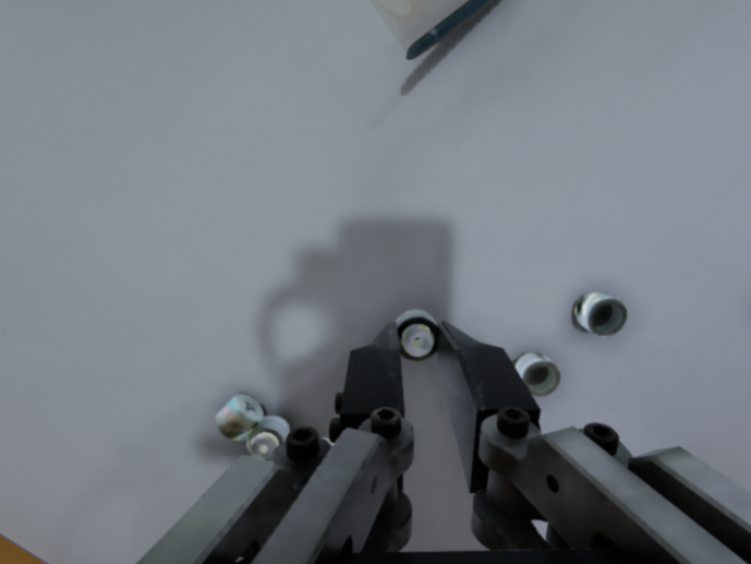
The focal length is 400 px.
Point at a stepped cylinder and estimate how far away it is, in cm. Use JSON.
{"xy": [415, 330], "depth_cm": 12.3}
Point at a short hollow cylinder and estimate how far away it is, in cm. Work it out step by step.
Pixel: (608, 319)
Opposite edges: (591, 332), (609, 296)
Span in the image = √((609 − 591)² + (332 − 296)²) = 40 px
Actual span ≈ 1.4 cm
Depth = focal length × actual span ÷ span in the image = 400 × 1.4 ÷ 40 = 14.0 cm
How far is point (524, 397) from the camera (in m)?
0.08
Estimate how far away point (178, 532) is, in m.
0.04
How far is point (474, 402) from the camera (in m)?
0.08
